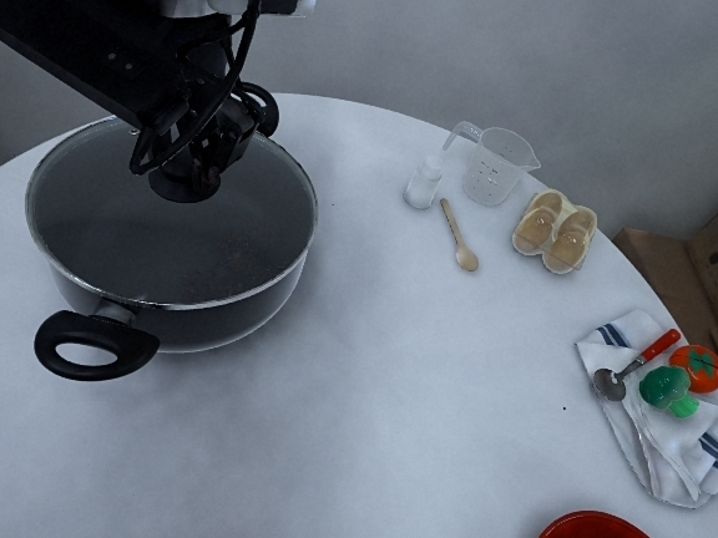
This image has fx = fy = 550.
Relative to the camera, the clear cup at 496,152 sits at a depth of 78.5 centimetres.
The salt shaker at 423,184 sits 71.1 centimetres from the camera.
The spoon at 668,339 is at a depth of 68.3 centimetres.
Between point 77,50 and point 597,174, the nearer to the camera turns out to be point 77,50.
